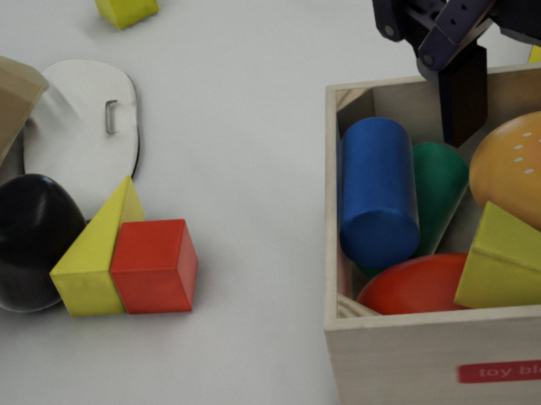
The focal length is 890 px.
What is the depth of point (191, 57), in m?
0.522
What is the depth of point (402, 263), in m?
0.326
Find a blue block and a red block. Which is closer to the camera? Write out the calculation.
Blue block: pixel (365, 218), depth ≈ 31.7 cm
Red block: pixel (139, 264), depth ≈ 36.8 cm
Depths: 31.7 < 36.8
Closer to the camera: blue block
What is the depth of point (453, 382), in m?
0.303
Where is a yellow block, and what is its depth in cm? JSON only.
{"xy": [77, 277], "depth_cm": 37.3}
